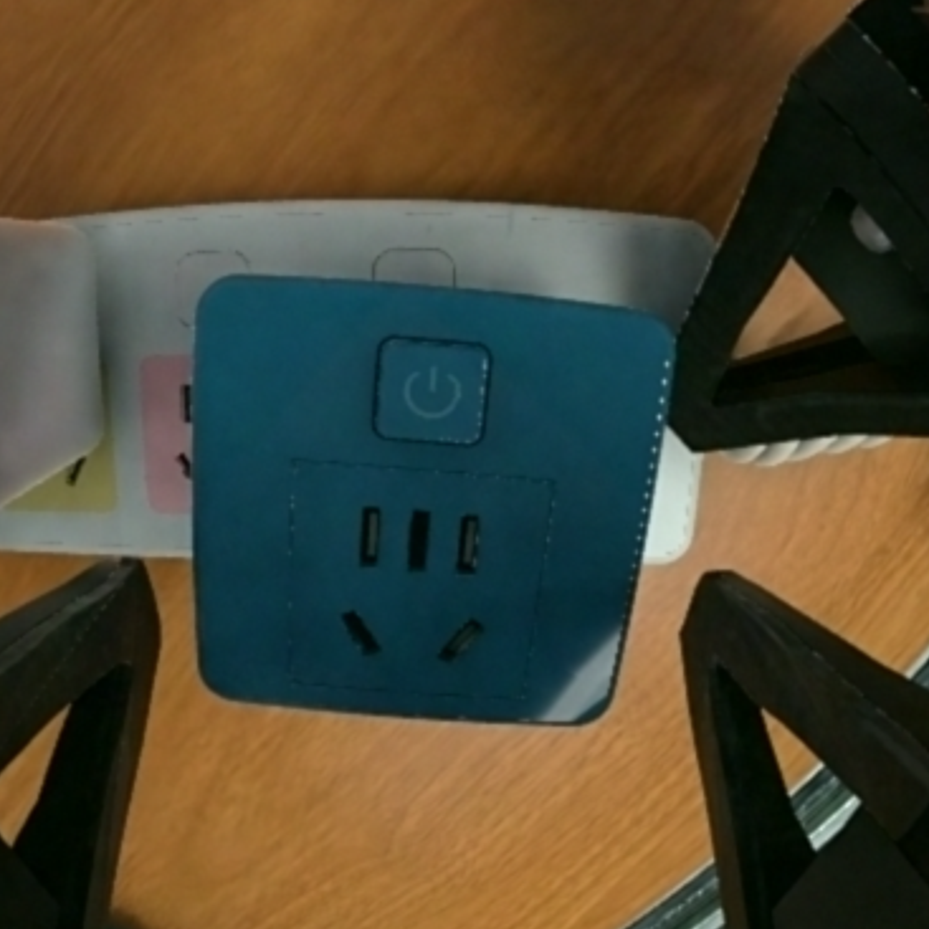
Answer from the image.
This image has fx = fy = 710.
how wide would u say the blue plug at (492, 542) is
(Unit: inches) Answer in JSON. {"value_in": 2.4}
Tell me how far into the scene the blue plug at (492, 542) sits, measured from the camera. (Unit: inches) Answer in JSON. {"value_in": 3.6}
